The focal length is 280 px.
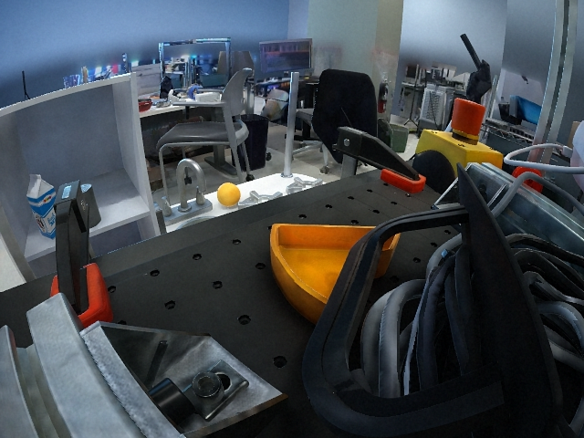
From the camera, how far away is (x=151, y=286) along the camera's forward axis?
0.123m

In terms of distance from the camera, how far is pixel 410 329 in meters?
0.095

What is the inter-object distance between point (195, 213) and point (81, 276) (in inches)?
24.01

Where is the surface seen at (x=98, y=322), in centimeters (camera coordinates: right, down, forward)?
(-5.0, 2.7, 5.5)

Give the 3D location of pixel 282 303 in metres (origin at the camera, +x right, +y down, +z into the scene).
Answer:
(-0.004, 0.038, 0.122)

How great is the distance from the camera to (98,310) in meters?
0.093

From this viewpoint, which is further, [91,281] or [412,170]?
[412,170]

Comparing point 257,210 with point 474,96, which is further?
point 474,96

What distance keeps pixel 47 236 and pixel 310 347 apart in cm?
47.2

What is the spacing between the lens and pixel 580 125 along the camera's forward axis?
0.481ft

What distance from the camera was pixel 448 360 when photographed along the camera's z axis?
0.308 ft

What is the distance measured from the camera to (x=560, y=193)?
0.156 metres

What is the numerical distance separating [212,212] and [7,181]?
0.514 meters

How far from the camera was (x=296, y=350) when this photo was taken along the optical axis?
0.101m

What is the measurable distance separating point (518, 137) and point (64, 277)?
1258 mm

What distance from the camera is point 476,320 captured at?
0.214 ft

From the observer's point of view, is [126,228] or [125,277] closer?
[125,277]
